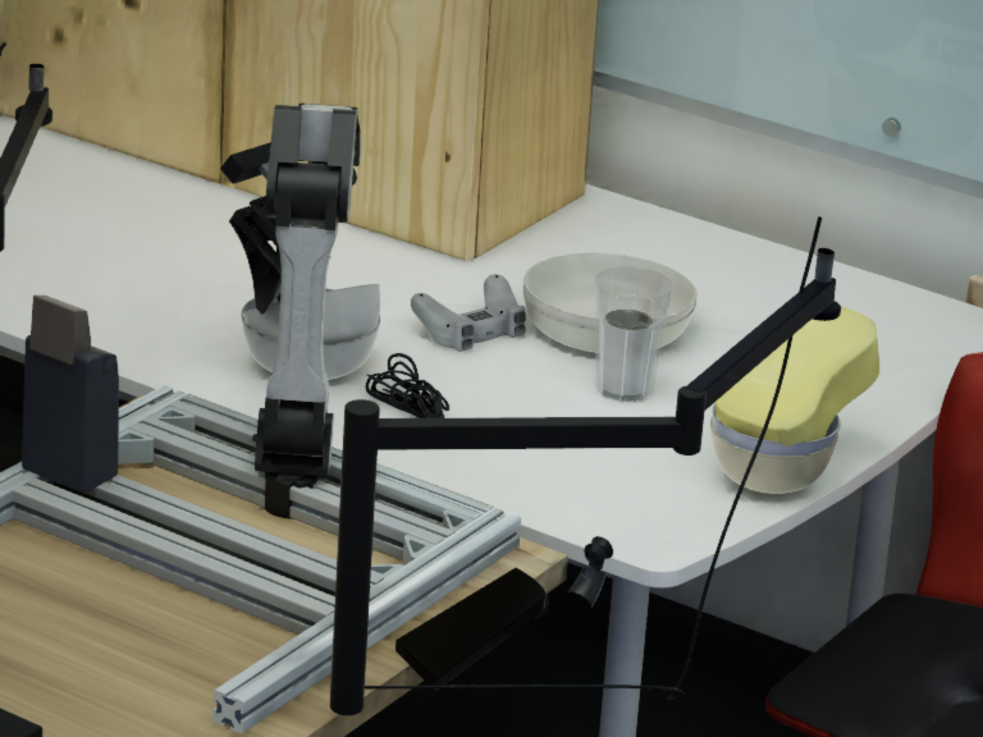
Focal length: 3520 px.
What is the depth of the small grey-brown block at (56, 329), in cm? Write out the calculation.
Physical span ~ 6.8 cm
Edge pixels: (32, 320), (90, 342)
Span in the image = sqrt((90 - 32)**2 + (342 - 320)**2) = 62 px
Depth = focal length * physical span / span in the image = 3520 * 6.8 / 62 = 386.1 cm
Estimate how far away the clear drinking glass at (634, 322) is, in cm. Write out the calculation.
Physical span ~ 16.6 cm
Edge pixels: (634, 266), (634, 401)
Span in the image = 401 - 266 = 135 px
Depth = focal length * physical span / span in the image = 3520 * 16.6 / 135 = 432.8 cm
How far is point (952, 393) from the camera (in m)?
4.340
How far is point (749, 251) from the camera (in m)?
4.736
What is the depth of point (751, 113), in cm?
475.4
